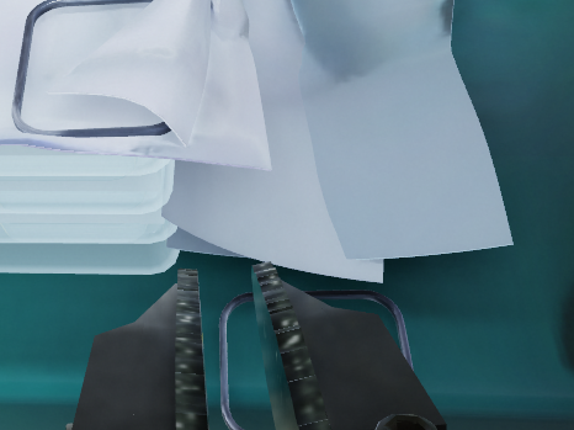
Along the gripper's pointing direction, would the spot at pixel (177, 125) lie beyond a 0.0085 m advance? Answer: Yes.
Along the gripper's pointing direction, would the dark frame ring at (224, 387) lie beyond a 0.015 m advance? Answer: Yes.
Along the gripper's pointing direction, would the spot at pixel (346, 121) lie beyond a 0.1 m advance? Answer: No.
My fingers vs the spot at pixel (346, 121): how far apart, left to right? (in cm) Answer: right: 3.6
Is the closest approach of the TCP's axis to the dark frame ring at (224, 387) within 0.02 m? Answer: No.
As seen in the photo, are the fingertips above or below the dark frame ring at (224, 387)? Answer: Above.
